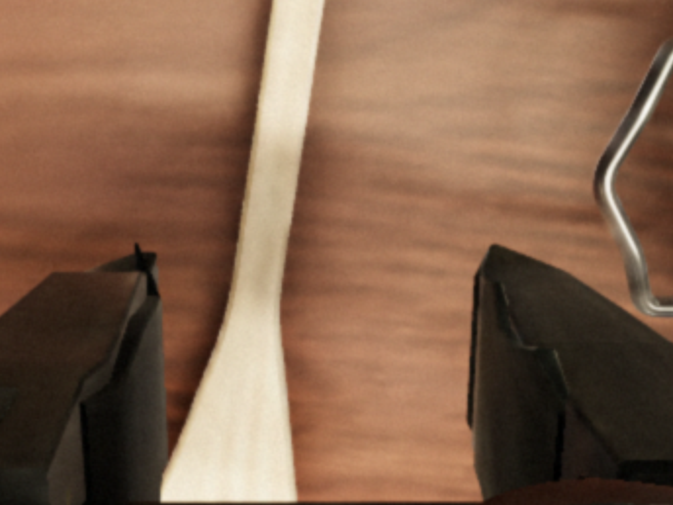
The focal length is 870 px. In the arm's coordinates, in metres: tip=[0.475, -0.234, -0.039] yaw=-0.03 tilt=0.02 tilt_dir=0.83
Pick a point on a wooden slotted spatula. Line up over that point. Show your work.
Wooden slotted spatula: pixel (208, 464)
Going straight down, the gripper lands at: (312, 250)
Offset right in the picture ≈ -0.018 m
Offset up in the picture ≈ -0.036 m
Picture right, in the arm's axes = (cos(yaw), sin(yaw)) = (cos(-0.03), sin(-0.03)) = (1.000, -0.030)
Picture up, in the arm's axes = (-sin(yaw), cos(yaw)) = (0.030, 1.000)
Move = offset right × picture right + offset up × picture up = -0.018 × (1.000, -0.030) + (-0.036) × (0.030, 1.000) = (-0.019, -0.035) m
New position = tip + move = (0.475, -0.234) + (-0.019, -0.035) = (0.456, -0.269) m
Length of the move = √((-0.019)² + (-0.035)²) = 0.040 m
Lined up already (within 0.02 m)? 0.040 ≥ 0.02, so no
